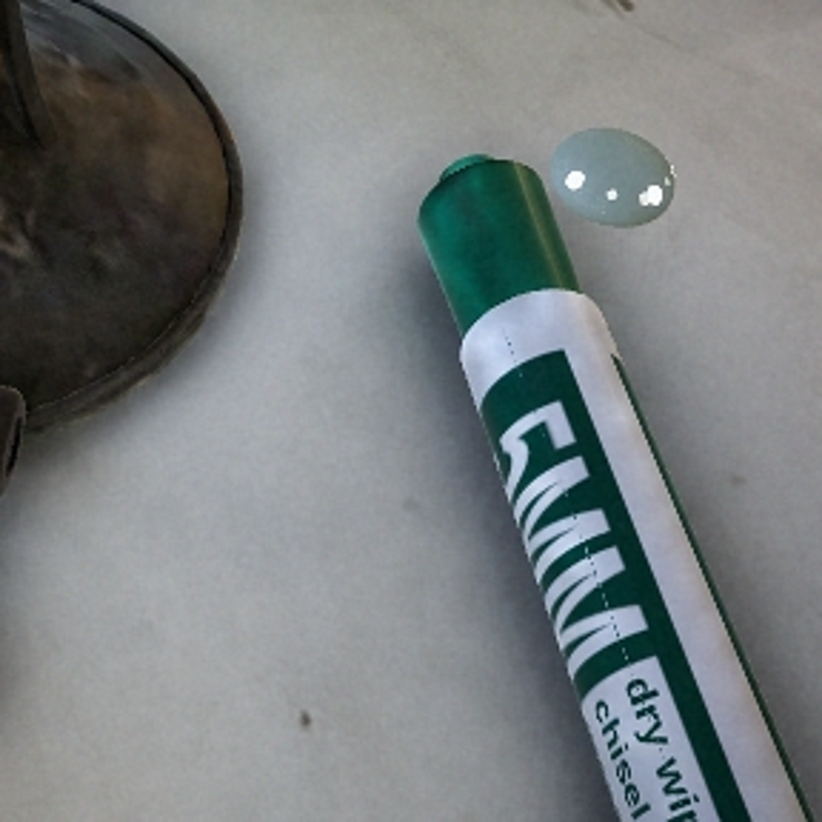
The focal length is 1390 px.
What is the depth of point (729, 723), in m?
0.13
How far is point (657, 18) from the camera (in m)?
0.23
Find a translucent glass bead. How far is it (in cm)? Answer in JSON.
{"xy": [603, 169], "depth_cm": 19.5}
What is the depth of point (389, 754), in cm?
14.6
